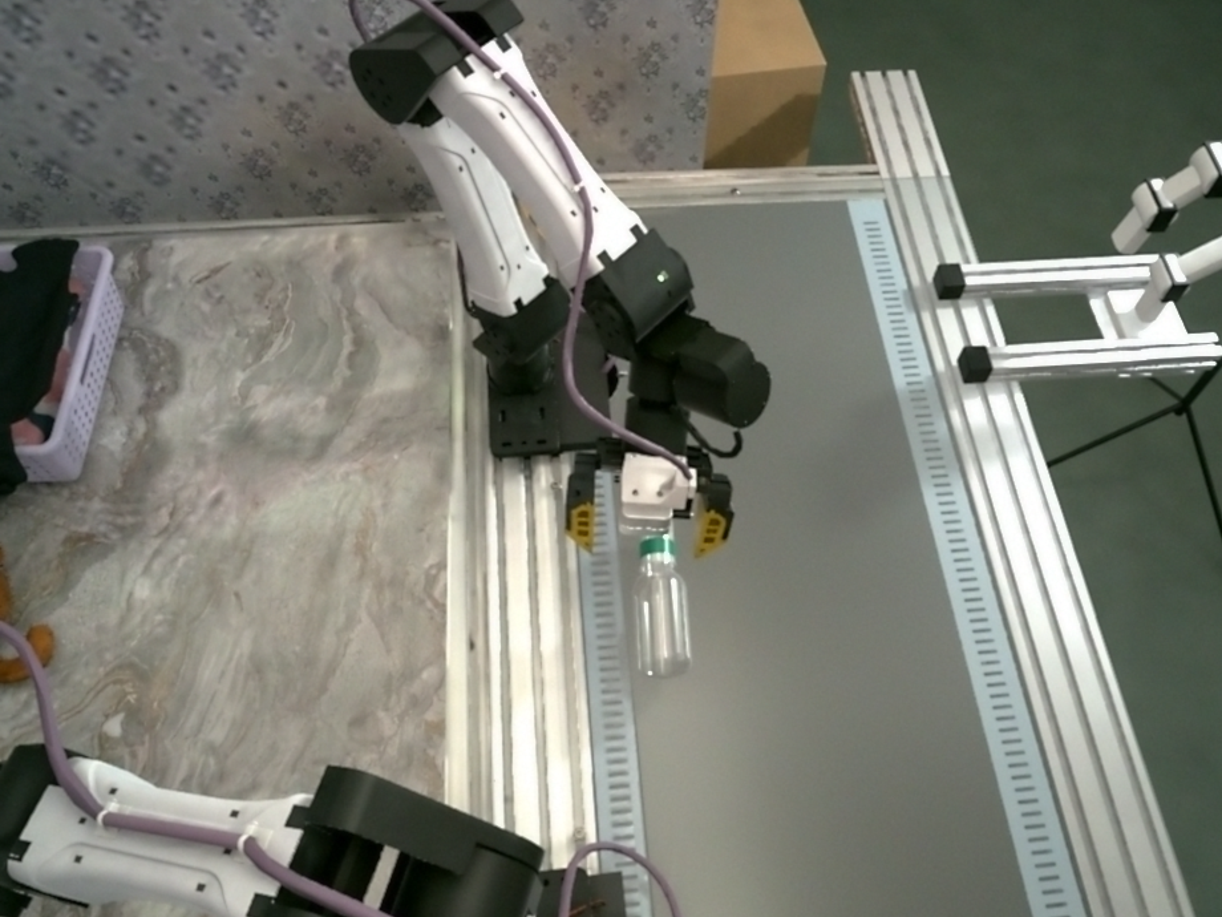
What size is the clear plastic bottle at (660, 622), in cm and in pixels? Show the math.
Actual size ≈ 11.0 cm
Edge pixels: (656, 562), (665, 679)
Size in the image = √((665 - 656)² + (679 - 562)²) = 117 px
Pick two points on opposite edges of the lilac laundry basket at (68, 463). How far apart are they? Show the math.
Actual size ≈ 25.2 cm
Edge pixels: (42, 481), (105, 248)
Size in the image = √((105 - 42)² + (481 - 248)²) = 241 px
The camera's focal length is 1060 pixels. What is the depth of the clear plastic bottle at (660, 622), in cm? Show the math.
Distance = focal length · actual size / size in the image = 1060 · 11.0 / 117 = 99.7 cm
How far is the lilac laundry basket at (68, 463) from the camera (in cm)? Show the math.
Distance = focal length · actual size / size in the image = 1060 · 25.2 / 241 = 110.8 cm
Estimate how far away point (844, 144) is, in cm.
249.0
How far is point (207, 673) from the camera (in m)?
0.97
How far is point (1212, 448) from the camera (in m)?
2.11
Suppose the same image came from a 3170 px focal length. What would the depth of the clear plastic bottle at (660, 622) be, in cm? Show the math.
Distance = focal length · actual size / size in the image = 3170 · 11.0 / 117 = 298.0 cm
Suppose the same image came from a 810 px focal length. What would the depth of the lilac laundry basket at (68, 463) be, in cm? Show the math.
Distance = focal length · actual size / size in the image = 810 · 25.2 / 241 = 84.7 cm
